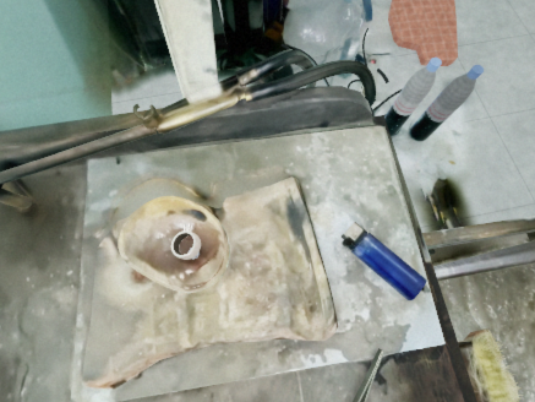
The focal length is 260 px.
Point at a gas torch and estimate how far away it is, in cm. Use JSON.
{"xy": [176, 120], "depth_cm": 22.5}
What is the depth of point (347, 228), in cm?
25.3
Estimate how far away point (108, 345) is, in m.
0.21
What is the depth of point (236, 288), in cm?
20.6
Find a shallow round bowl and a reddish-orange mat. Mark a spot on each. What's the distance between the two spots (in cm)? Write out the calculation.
Shallow round bowl: pixel (147, 226), depth ≈ 21.6 cm
Reddish-orange mat: pixel (413, 16), depth ≈ 124.0 cm
Offset across the image ≈ 123.3 cm
Depth offset = 124.0 - 21.6 = 102.4 cm
Total distance = √(offset across the image² + depth offset²) = √(123.3² + 102.4²) = 160.3 cm
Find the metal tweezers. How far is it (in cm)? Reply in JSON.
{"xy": [362, 396], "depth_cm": 21.1}
